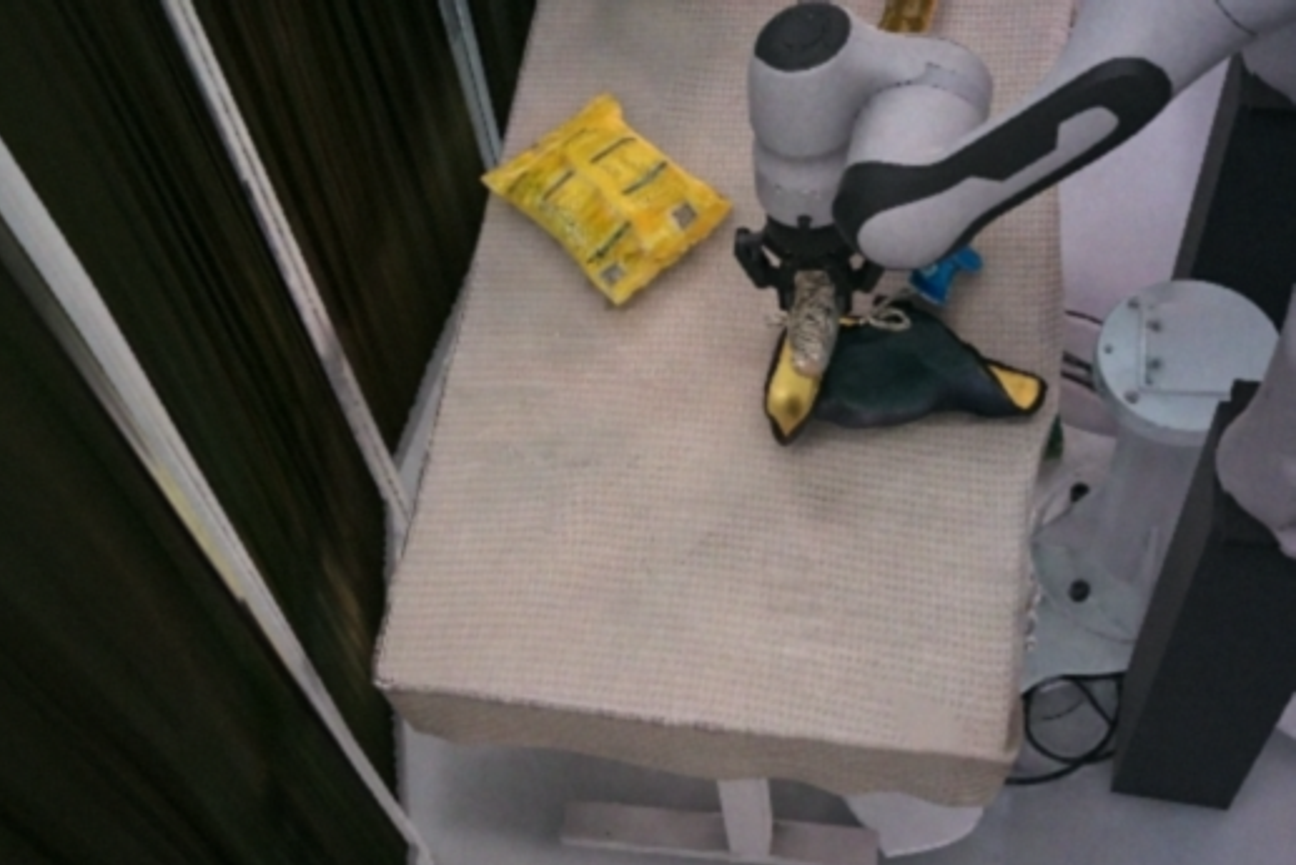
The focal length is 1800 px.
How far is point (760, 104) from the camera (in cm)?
133.9
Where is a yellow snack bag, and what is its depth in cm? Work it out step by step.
Pixel: (610, 169)
Edge pixels: (561, 242), (649, 145)
Span in pixels = √((649 - 561)² + (242 - 145)²) = 131 px
Actual span ≈ 14.4 cm
Distance = focal length · actual span / span in pixels = 1800 · 14.4 / 131 = 197.9 cm
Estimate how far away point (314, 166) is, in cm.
211.9
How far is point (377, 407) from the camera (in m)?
2.486
